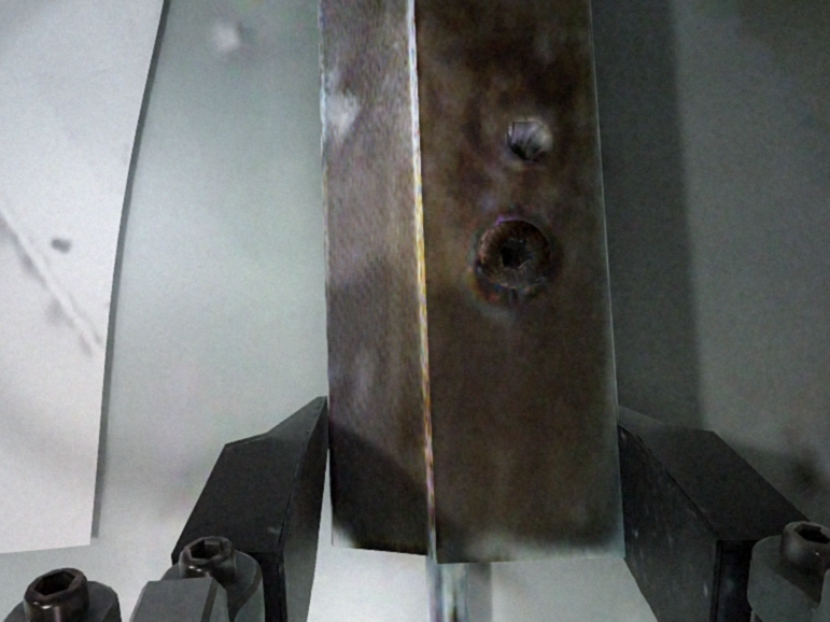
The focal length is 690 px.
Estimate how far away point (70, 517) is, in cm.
15.4
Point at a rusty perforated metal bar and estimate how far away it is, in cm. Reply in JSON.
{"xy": [430, 34], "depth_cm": 11.0}
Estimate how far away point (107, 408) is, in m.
0.158
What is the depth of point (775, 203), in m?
0.144
